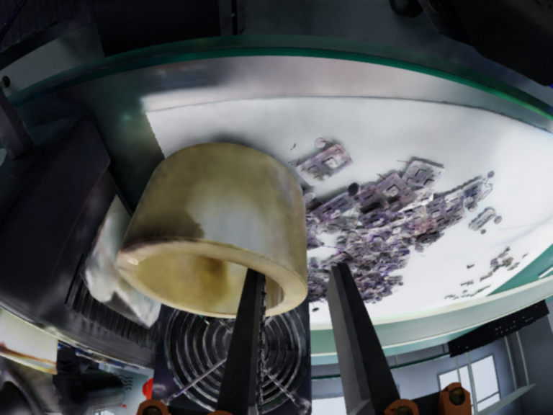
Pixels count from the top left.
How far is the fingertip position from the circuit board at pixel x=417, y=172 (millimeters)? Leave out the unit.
83

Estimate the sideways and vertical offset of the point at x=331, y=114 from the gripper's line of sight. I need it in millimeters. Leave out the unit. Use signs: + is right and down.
(13, -72)

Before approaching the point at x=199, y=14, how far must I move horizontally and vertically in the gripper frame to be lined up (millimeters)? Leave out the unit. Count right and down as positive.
(-122, -196)

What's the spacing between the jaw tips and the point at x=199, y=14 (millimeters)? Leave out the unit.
378

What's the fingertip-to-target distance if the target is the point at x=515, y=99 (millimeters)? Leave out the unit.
151

